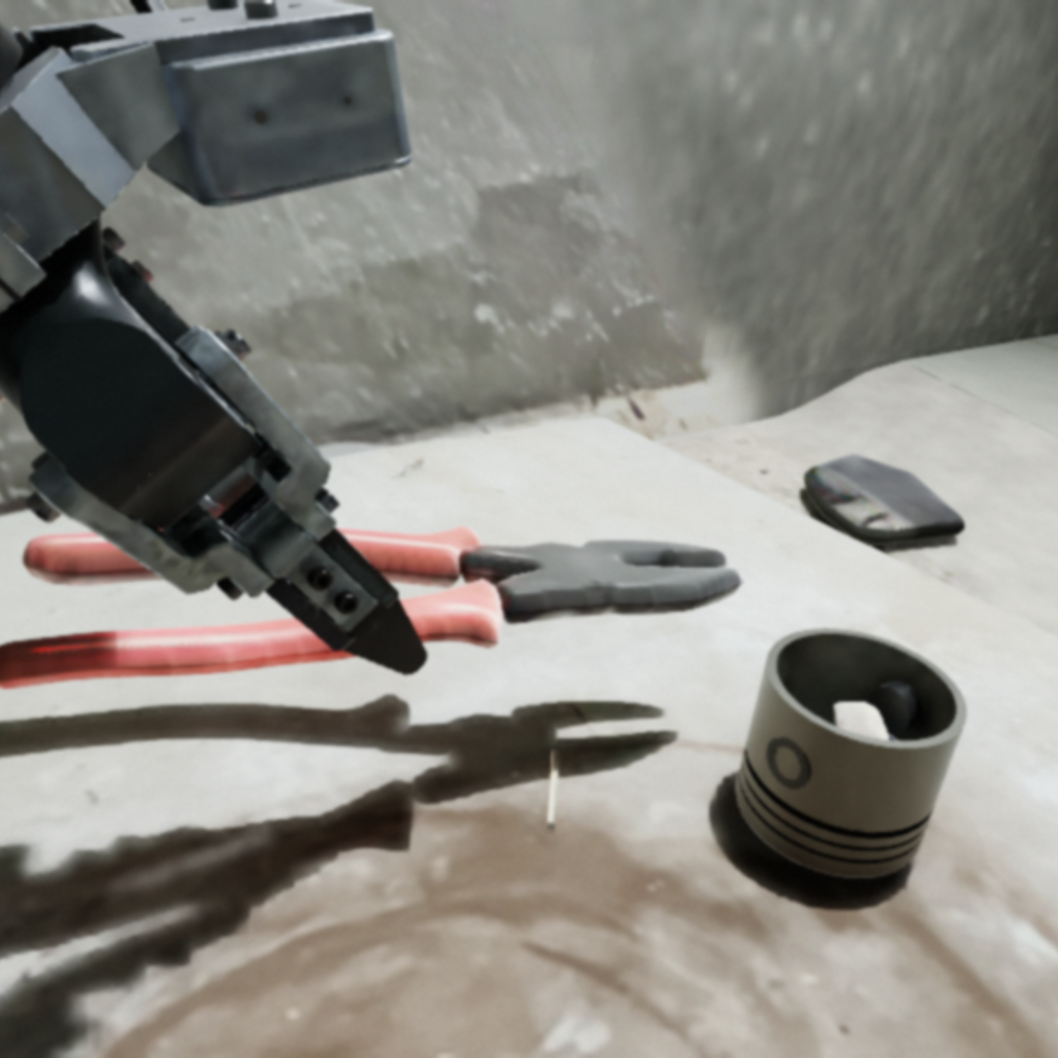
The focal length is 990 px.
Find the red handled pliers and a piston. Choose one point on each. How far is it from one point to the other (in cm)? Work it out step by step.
Red handled pliers: at (522, 597), depth ~ 28.7 cm
Piston: at (788, 785), depth ~ 29.2 cm
Offset in the image plane ~ 9.6 cm
Depth offset = 29.2 - 28.7 = 0.5 cm
Straight-line distance = sqrt(offset in the image plane**2 + depth offset**2) = sqrt(9.6**2 + 0.5**2) = 9.6 cm
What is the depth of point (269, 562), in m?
0.197
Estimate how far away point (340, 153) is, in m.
0.180
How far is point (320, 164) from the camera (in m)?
0.179
